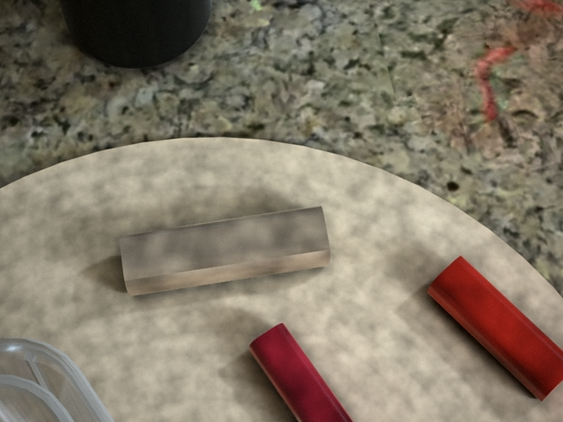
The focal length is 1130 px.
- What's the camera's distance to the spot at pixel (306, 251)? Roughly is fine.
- about 48 cm
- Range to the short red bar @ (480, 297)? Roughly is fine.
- about 48 cm
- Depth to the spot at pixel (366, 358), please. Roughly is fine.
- about 49 cm
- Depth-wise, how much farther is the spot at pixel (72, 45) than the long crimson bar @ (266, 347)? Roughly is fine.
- about 8 cm
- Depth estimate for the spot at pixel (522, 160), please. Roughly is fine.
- about 53 cm
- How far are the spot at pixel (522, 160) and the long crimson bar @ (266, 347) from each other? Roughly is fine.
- about 15 cm
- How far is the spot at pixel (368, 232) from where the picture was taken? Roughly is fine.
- about 51 cm
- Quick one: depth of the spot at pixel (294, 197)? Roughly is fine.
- about 52 cm
